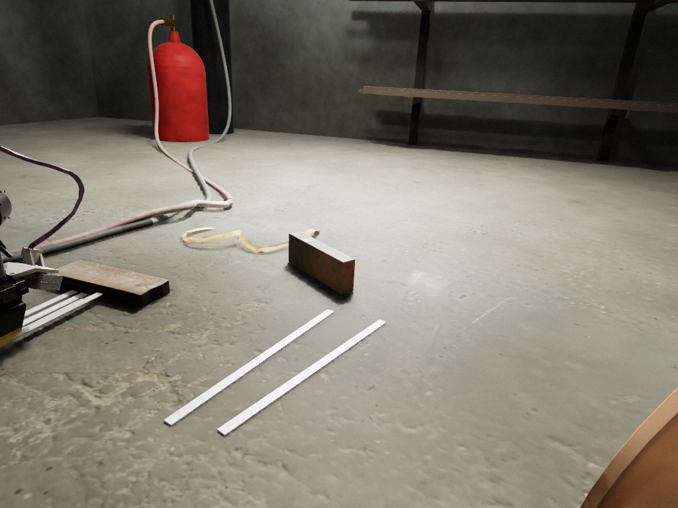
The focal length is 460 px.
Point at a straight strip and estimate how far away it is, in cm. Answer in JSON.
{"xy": [320, 317], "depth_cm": 78.1}
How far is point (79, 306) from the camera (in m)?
0.756
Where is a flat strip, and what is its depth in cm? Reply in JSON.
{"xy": [83, 301], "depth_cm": 77.1}
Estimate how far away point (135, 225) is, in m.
1.148
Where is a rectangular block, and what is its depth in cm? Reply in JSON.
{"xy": [304, 254], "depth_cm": 94.9}
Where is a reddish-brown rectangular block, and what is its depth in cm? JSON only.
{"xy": [87, 276], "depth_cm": 83.3}
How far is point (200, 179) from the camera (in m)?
1.635
